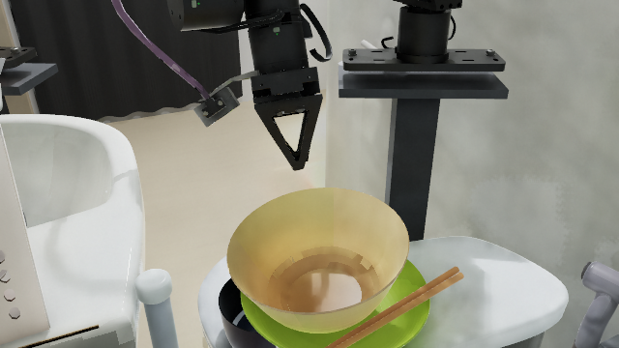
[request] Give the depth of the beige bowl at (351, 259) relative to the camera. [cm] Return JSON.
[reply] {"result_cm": 54.9}
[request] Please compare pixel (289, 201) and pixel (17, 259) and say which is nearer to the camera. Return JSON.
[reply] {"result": "pixel (17, 259)"}
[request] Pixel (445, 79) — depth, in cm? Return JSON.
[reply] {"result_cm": 66.0}
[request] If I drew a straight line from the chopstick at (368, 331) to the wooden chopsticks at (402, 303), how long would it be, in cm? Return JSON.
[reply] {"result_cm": 5.2}
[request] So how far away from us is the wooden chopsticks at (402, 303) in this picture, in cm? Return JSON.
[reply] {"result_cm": 48.9}
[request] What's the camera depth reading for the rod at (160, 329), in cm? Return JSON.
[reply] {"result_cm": 34.9}
